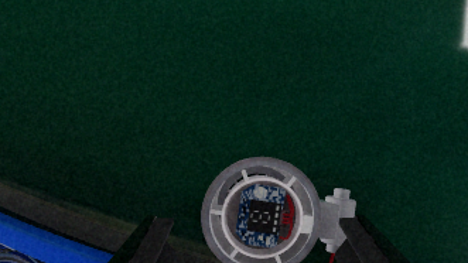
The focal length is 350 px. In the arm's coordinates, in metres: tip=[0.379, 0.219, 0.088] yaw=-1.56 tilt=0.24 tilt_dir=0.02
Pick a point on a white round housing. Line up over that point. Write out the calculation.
White round housing: at (275, 212)
Spot straight below the gripper: (255, 223)
Error right in the image ≈ 0.010 m
Error up in the image ≈ 0.006 m
Image right, in the arm's axes = (cos(yaw), sin(yaw)) = (cos(-1.56), sin(-1.56)) = (0.011, -1.000)
Image up, in the arm's axes = (-sin(yaw), cos(yaw)) = (1.000, 0.011)
Move = error right * image right + error up * image up = 0.010 * (0.011, -1.000) + 0.006 * (1.000, 0.011) = (0.006, -0.010) m
Goal = tip + move = (0.379, 0.219) + (0.006, -0.010) = (0.385, 0.209) m
Distance to move = sqrt(0.006^2 + (-0.010)^2) = 0.012 m
Lined up to begin with (within 0.02 m)? 0.012 < 0.02, so yes
